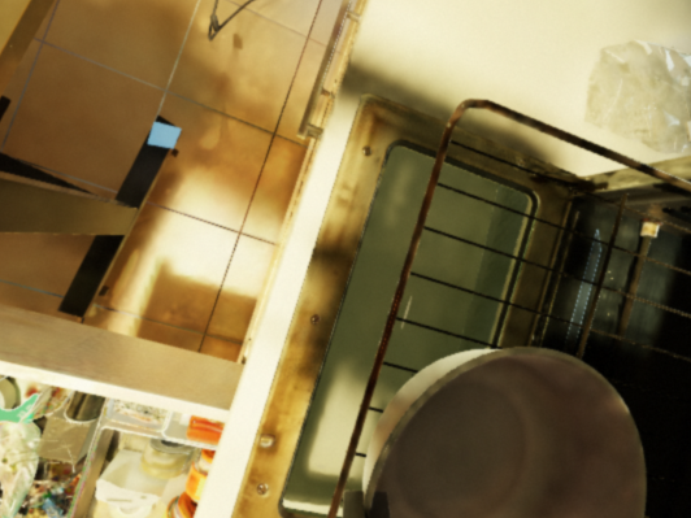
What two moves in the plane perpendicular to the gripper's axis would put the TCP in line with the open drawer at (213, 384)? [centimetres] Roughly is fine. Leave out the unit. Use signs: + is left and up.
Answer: 17, -8
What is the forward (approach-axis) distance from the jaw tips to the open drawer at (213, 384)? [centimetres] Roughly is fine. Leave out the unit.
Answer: 30
